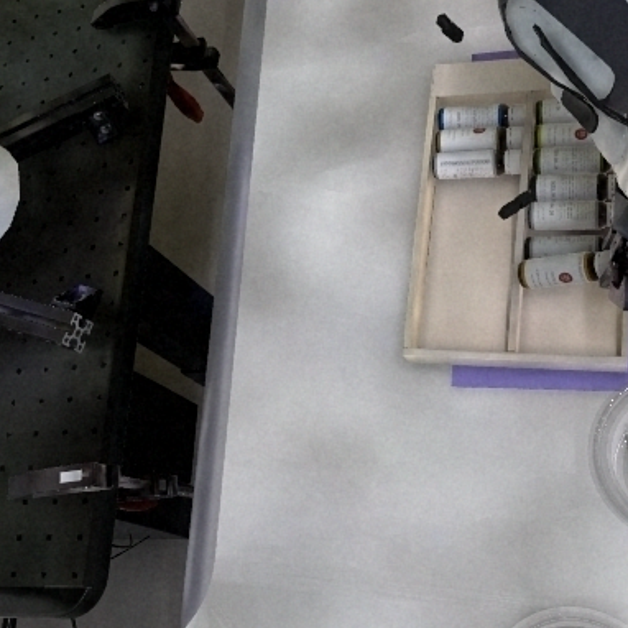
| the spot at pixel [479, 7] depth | 88.8 centimetres |
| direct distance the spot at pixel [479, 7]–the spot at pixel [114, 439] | 53.9 centimetres |
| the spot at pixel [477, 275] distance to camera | 79.4 centimetres |
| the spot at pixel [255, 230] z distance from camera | 88.6 centimetres |
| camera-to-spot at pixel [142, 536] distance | 157.0 centimetres |
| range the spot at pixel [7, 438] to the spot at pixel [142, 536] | 78.4 centimetres |
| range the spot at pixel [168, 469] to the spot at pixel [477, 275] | 88.8 centimetres |
